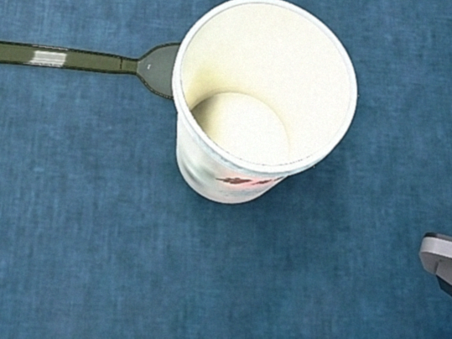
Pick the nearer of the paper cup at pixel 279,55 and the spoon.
The paper cup.
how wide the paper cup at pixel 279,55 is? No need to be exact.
7cm.
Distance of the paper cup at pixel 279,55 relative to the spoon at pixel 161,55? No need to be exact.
7cm.
